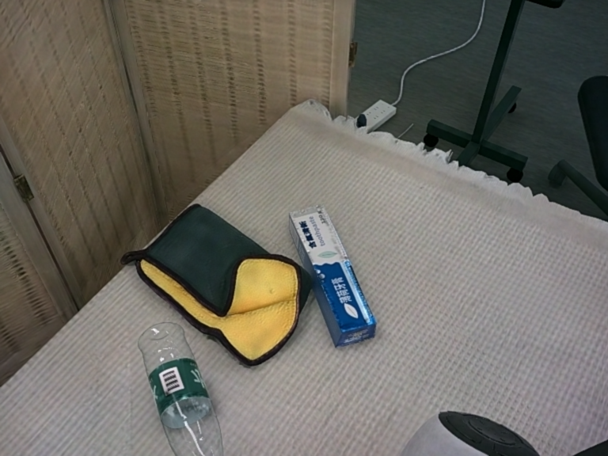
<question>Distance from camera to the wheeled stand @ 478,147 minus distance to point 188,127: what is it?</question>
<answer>0.71 metres.</answer>
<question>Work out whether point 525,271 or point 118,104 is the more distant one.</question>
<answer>Point 118,104.</answer>
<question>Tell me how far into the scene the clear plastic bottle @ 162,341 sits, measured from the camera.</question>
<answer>0.77 metres.</answer>
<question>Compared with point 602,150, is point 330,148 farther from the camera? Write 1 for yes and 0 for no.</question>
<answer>0</answer>
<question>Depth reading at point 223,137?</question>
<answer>1.35 metres.</answer>
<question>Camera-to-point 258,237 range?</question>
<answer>0.97 metres.</answer>
